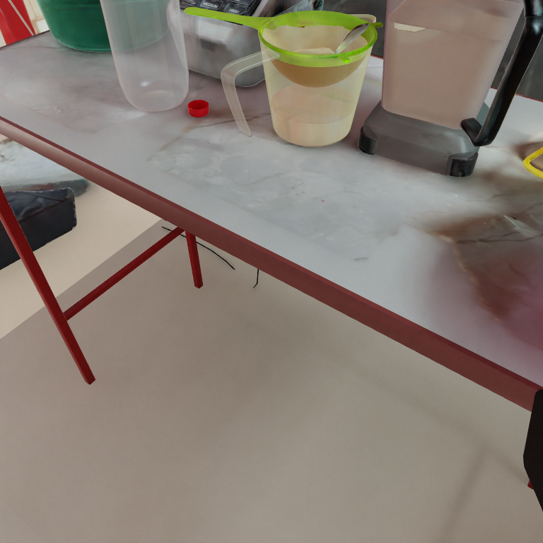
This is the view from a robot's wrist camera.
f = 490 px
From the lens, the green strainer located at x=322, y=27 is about 65 cm away.
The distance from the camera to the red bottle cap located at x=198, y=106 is 73 cm.
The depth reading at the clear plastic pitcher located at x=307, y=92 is 58 cm.
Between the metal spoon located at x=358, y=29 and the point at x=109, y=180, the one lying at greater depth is the point at x=109, y=180.
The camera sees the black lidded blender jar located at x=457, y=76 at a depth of 54 cm.
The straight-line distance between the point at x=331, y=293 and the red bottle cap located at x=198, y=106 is 40 cm.
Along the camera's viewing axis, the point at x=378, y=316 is 46 cm out.
